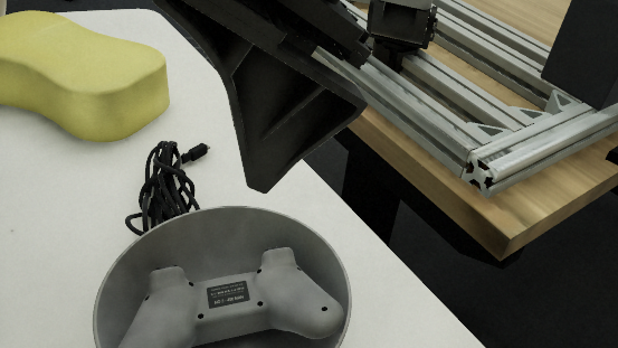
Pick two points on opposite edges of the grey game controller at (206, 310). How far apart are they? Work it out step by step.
Actual size ≈ 12.8 cm
Edges: (128, 329), (317, 284)
Size in pixels = √((317 − 128)² + (329 − 284)²) = 194 px
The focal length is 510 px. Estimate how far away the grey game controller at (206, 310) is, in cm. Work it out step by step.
Depth = focal length × actual size ÷ size in pixels = 510 × 12.8 ÷ 194 = 33.6 cm
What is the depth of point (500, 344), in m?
1.262
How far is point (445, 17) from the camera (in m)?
0.790
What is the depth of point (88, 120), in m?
0.532
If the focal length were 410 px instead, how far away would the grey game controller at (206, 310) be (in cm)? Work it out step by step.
Depth = focal length × actual size ÷ size in pixels = 410 × 12.8 ÷ 194 = 27.1 cm
